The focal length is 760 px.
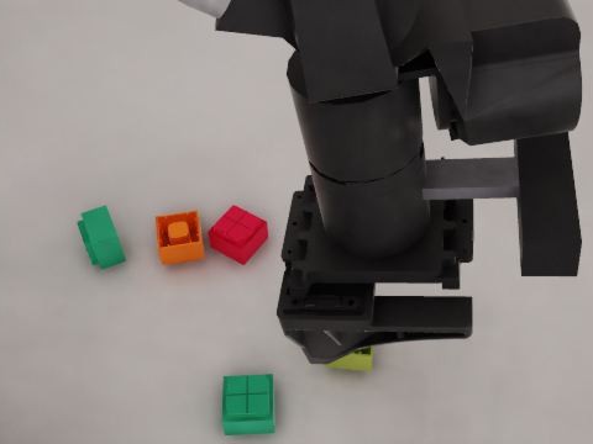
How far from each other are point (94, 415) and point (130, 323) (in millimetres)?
70

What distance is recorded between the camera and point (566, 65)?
30.9 centimetres

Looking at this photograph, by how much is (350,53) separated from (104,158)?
1.340 feet

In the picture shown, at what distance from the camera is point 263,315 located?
54.0cm

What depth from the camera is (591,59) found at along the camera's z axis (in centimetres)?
71.1

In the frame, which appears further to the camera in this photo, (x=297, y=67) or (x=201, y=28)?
(x=201, y=28)

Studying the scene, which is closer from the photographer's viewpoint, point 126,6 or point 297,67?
point 297,67

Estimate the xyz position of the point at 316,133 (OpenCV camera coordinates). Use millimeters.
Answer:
(9, -39, 334)

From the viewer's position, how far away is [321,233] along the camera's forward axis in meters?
0.41

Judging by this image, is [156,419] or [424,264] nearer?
[424,264]

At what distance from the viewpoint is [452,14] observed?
1.001 ft

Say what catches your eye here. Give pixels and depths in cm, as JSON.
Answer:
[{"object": "orange toy brick", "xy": [187, 238], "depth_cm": 56.1}, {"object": "green toy brick", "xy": [245, 412], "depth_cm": 46.6}, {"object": "red toy brick", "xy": [234, 239], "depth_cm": 55.5}]

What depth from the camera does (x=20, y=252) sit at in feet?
1.91

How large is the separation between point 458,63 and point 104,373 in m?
0.33

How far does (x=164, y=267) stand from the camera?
56.9cm

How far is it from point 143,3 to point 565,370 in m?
0.55

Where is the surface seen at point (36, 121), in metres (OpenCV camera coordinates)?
(-0.230, -0.089, 0.676)

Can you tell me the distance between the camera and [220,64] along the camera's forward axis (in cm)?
72.0
